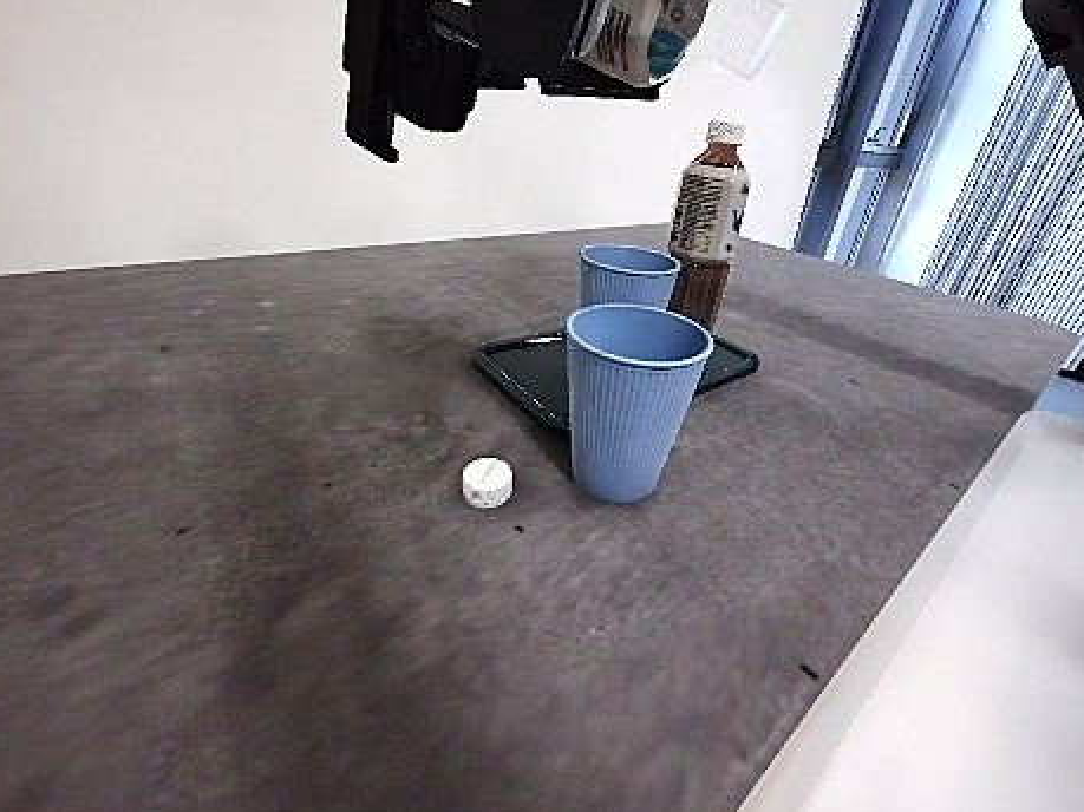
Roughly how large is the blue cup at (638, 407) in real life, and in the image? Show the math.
Actual size ≈ 12.2 cm
Opposite edges: (638, 305), (638, 499)
Apparent size = 499 - 305 = 194 px
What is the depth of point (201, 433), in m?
0.312
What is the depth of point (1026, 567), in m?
0.272
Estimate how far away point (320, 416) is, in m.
0.340
